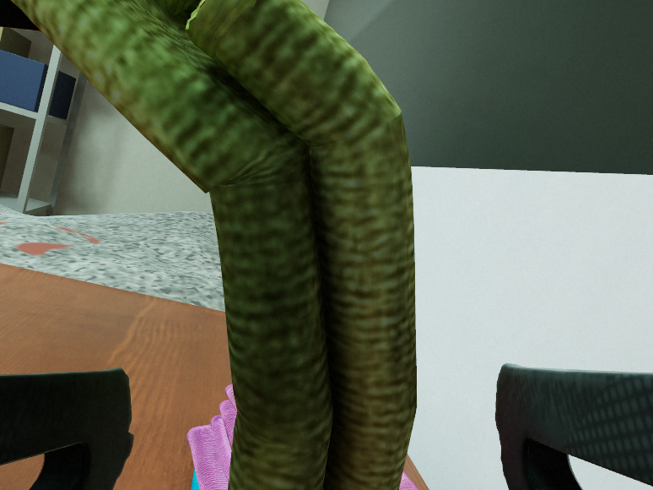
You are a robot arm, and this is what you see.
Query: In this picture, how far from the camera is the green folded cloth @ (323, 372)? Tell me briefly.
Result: About 2.5 inches.
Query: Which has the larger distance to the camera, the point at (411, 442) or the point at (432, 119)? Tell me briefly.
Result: The farther one is the point at (432, 119).
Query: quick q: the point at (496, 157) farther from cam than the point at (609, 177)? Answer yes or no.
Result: yes
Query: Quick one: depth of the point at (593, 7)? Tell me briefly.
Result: The point at (593, 7) sits about 17.5 inches away.
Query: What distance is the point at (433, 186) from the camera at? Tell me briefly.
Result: Around 26.6 inches.
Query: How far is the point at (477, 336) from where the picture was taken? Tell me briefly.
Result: 18.9 inches or so.
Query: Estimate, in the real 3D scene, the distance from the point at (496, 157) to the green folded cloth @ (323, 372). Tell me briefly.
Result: Roughly 20.9 inches in a straight line.
